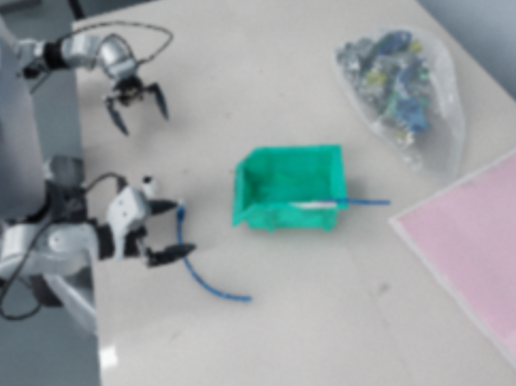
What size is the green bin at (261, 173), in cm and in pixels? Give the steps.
True size ≈ 17.9 cm
Edge pixels: (234, 188), (344, 188)
Apparent size = 344 − 234 = 110 px
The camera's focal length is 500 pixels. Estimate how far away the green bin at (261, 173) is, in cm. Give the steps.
Distance from the camera = focal length × true size / apparent size = 500 × 17.9 / 110 = 81.4 cm
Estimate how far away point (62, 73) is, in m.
2.46
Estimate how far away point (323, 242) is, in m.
0.79
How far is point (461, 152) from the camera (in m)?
0.86
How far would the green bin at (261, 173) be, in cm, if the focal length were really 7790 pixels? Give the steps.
Distance from the camera = focal length × true size / apparent size = 7790 × 17.9 / 110 = 1267.6 cm
